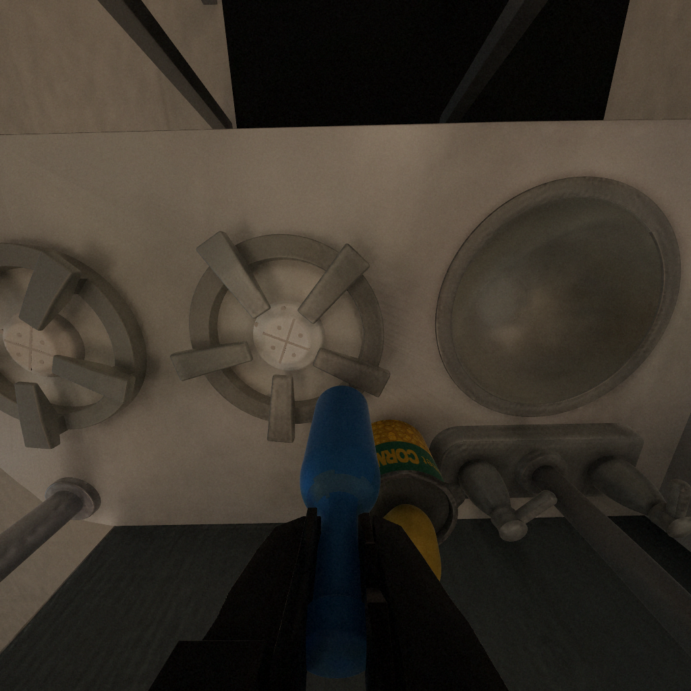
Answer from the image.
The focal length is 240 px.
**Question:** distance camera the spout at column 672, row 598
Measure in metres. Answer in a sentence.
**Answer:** The distance from the camera to the spout at column 672, row 598 is 0.106 metres.

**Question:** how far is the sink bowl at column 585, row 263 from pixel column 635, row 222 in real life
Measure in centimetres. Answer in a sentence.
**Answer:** The distance separating pixel column 635, row 222 and the sink bowl at column 585, row 263 is roughly 4.0 centimetres.

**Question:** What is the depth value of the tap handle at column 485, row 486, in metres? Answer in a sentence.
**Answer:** The distance from the camera to the tap handle at column 485, row 486 is 0.163 metres.

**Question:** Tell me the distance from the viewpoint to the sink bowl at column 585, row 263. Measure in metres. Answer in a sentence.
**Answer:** The camera sees the sink bowl at column 585, row 263 at a depth of 0.193 metres.

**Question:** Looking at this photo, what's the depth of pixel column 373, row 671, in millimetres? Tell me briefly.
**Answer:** Pixel column 373, row 671 is at a depth of 37 millimetres.

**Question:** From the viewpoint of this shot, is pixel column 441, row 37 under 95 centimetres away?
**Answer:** Yes.

